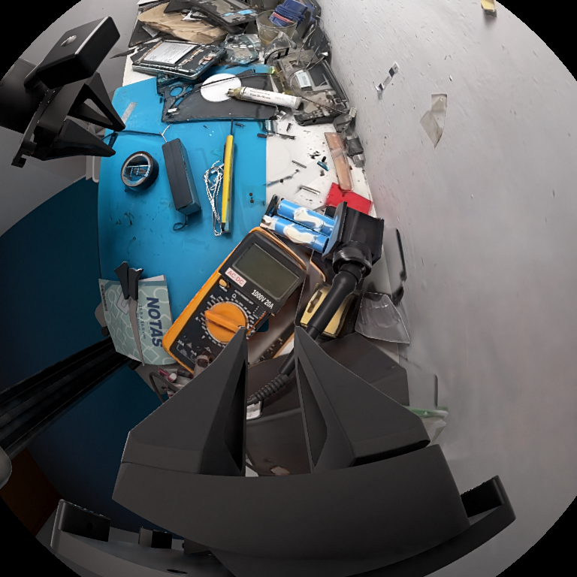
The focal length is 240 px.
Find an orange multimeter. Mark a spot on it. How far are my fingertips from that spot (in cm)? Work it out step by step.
Where the fingertips would meet: pixel (270, 337), depth ≈ 11.6 cm
Orange multimeter: pixel (196, 343), depth ≈ 26.1 cm
Forward = object depth - fingertip depth = 26.1 - 11.6 = 14.5 cm
Right of the fingertips ≈ -9.6 cm
Down from the fingertips ≈ 3.9 cm
Straight-line distance = √(forward² + right² + down²) = √(14.5² + (-9.6)² + 3.9²) = 17.8 cm
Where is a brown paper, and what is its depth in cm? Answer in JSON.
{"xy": [200, 28], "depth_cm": 22.5}
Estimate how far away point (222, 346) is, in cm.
26.5
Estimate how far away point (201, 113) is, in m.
0.258
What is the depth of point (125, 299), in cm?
26.4
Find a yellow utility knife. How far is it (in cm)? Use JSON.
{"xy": [225, 228], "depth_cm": 26.5}
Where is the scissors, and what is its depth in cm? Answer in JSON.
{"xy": [129, 287], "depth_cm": 26.1}
